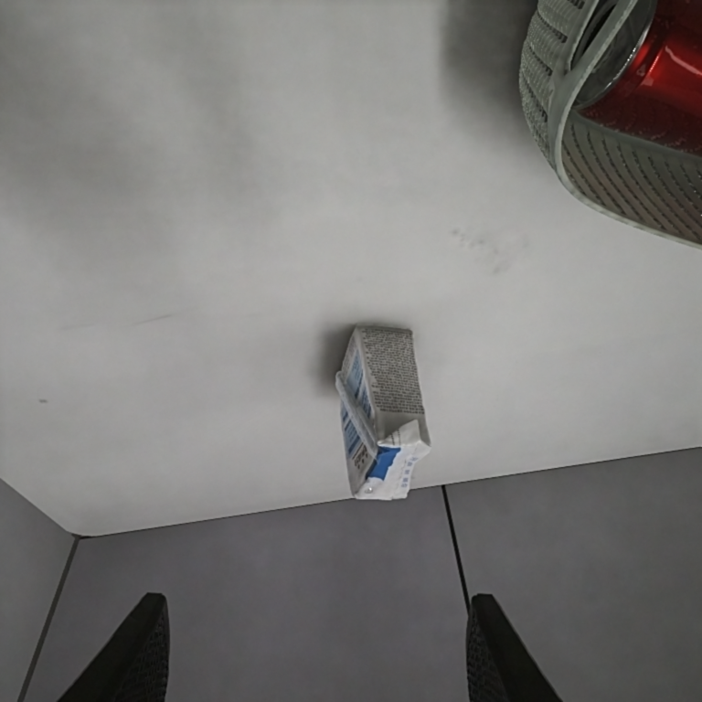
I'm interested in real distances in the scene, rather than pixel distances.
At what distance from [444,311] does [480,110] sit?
0.445ft

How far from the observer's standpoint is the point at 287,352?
0.369m

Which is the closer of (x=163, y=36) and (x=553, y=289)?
(x=163, y=36)

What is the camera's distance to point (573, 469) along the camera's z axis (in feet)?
1.671

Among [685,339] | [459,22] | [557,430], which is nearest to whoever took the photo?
[459,22]

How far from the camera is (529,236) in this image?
1.032 ft

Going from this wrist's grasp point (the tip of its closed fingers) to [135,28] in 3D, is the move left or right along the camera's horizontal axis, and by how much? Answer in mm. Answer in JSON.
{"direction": "left", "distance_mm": 90}

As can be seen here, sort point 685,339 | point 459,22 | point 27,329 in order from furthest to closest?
1. point 685,339
2. point 27,329
3. point 459,22

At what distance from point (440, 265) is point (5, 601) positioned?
47.1cm

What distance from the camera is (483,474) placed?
0.511 metres

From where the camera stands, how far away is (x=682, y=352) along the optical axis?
0.402m

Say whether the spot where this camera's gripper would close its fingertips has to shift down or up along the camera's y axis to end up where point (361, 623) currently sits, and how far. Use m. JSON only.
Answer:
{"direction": "down", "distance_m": 0.177}

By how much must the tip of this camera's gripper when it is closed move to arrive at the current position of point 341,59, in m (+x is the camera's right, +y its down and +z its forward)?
(0.003, -0.205, 0.124)

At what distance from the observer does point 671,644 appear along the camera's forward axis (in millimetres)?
391

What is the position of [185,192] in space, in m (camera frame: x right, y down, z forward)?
(-0.093, -0.089, 0.278)

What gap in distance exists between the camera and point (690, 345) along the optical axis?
1.304 ft

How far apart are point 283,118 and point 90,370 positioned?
0.237m

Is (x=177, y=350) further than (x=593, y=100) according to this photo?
Yes

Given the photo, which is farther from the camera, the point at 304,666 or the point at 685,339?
the point at 304,666

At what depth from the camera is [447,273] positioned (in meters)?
0.330

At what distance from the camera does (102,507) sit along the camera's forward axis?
19.69 inches

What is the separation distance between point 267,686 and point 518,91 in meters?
0.471

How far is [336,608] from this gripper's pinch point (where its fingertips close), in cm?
37.5

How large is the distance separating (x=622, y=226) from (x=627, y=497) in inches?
11.54

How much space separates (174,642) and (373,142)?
0.454 meters

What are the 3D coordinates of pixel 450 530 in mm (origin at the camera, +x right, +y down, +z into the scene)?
(97, 176, 484)

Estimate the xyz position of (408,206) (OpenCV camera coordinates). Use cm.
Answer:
(3.4, -8.6, 29.4)
